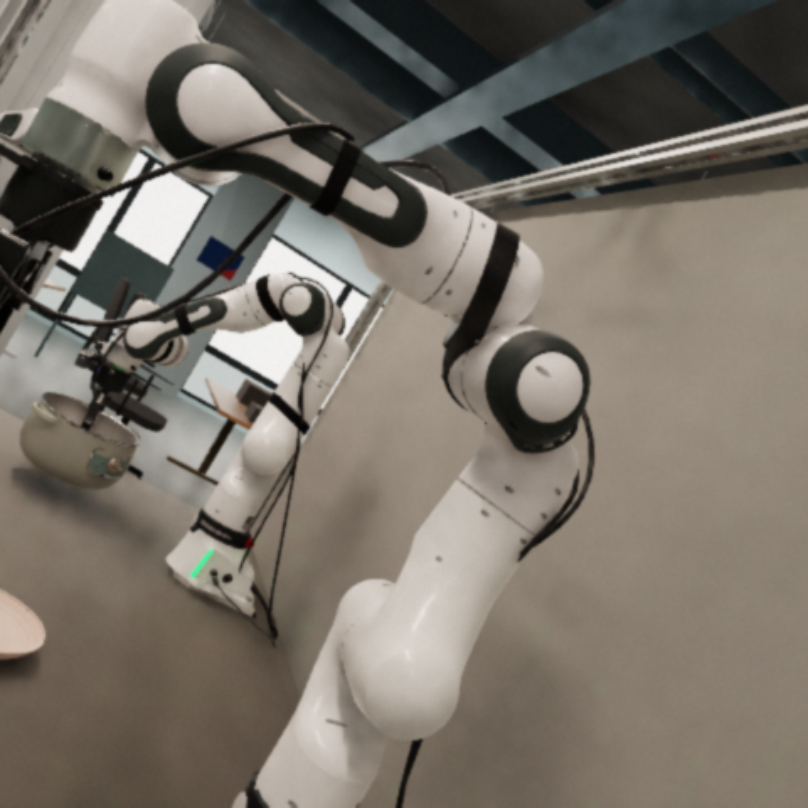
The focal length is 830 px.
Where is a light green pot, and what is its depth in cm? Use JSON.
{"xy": [49, 441], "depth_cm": 183.3}
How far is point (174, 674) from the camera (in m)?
1.41
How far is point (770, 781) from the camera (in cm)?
72.5
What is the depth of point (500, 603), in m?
1.22
